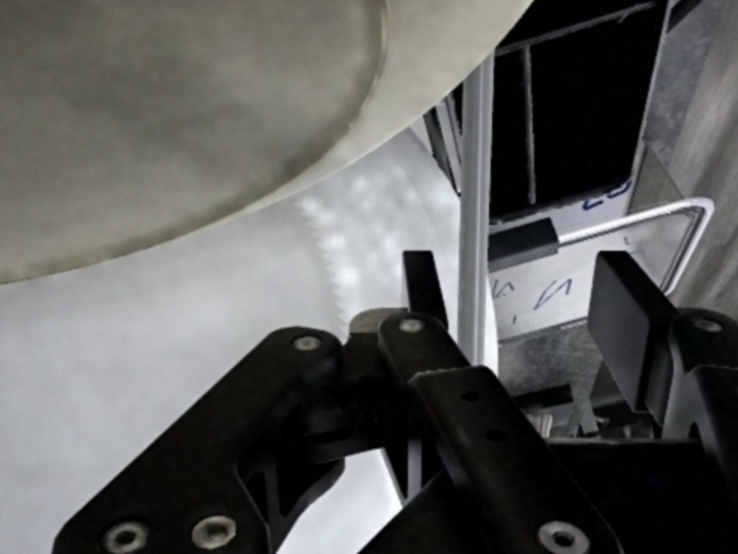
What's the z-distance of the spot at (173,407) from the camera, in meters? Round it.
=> 0.20 meters or so.
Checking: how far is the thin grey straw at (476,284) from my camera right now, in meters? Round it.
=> 0.19 meters.
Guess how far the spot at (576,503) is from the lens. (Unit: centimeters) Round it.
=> Around 8 centimeters.
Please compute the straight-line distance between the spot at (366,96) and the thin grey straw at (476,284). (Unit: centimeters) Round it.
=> The distance is about 9 centimeters.
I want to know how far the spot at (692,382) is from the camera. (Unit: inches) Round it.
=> It's roughly 4 inches from the lens.
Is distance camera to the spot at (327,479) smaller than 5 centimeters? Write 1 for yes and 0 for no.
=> 0
